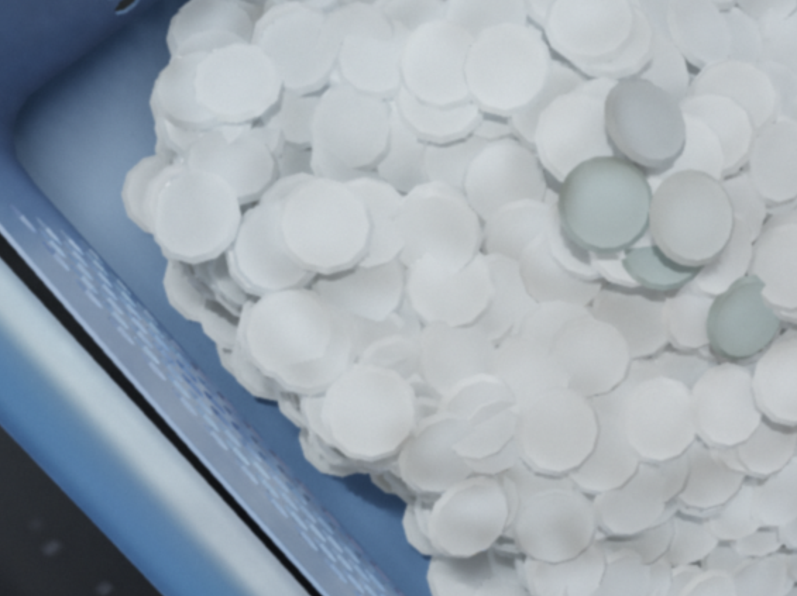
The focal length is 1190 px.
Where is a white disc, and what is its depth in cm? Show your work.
Pixel: (542, 443)
Endpoints: (526, 462), (588, 400)
Span in the image = √((588 − 526)² + (462 − 400)²) = 88 px
Physical span ≈ 1.5 cm
Depth = focal length × physical span / span in the image = 1190 × 1.5 / 88 = 20.3 cm
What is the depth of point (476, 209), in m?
0.202
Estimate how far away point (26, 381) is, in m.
0.158
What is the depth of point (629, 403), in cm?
20.9
